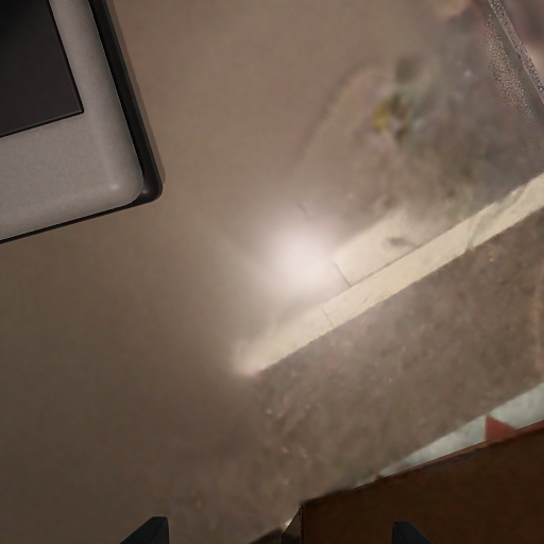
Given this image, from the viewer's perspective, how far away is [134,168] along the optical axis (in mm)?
838

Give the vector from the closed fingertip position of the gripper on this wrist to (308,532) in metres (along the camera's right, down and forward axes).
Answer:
(0.066, 0.428, 0.935)

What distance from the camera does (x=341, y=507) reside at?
3.521ft

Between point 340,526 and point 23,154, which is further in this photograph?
point 340,526

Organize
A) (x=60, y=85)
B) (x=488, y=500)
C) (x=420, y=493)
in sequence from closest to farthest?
1. (x=60, y=85)
2. (x=488, y=500)
3. (x=420, y=493)

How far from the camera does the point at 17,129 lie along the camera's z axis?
2.619 ft

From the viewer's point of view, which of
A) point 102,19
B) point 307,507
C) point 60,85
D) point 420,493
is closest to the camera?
point 60,85

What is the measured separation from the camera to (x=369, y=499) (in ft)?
3.478

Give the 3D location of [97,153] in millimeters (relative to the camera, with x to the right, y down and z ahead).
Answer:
(-249, -169, 808)

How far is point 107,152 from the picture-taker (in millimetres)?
811

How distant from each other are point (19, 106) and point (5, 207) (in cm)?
14.6

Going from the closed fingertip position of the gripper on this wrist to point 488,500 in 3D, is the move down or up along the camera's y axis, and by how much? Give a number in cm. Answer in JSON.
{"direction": "down", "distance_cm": 32.4}

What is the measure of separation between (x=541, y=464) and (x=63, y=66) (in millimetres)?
978

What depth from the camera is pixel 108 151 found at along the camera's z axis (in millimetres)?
811

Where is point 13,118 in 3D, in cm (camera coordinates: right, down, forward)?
(-36.3, -21.6, 79.6)

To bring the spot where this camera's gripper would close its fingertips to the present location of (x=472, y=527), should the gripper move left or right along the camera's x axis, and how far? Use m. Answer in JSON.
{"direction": "right", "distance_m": 0.313}

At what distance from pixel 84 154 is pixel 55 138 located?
0.046 metres

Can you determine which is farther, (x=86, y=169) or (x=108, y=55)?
(x=108, y=55)

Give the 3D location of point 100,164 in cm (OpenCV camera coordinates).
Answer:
(-24.6, -15.4, 81.1)

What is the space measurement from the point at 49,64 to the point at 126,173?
177mm

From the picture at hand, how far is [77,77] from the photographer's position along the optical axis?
0.789 metres

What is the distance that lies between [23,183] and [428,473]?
861 millimetres

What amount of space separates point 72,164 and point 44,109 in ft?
0.268

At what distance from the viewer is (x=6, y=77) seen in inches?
30.90

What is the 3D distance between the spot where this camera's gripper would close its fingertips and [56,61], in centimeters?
81.0

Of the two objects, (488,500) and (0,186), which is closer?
(0,186)

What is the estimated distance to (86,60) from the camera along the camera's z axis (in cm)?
79.2
